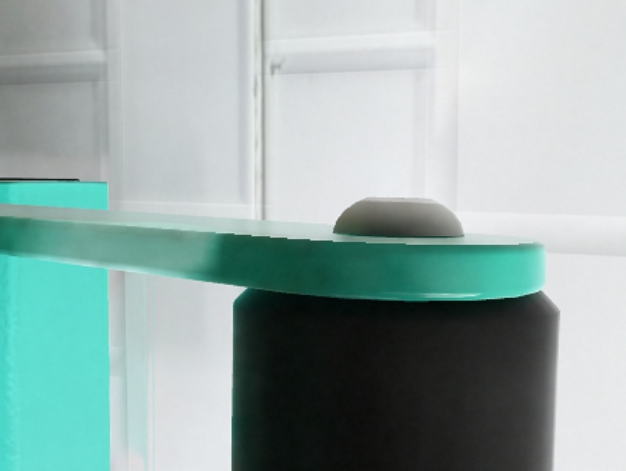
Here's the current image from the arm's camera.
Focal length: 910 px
Depth reading at the point at (x=380, y=37)?
=> Around 15.8 inches
What's the range from the camera to the point at (x=432, y=229)?
=> Around 2.8 inches
Between the point at (x=550, y=168) and the point at (x=500, y=405), which is further from where the shot was taken?
=> The point at (x=550, y=168)
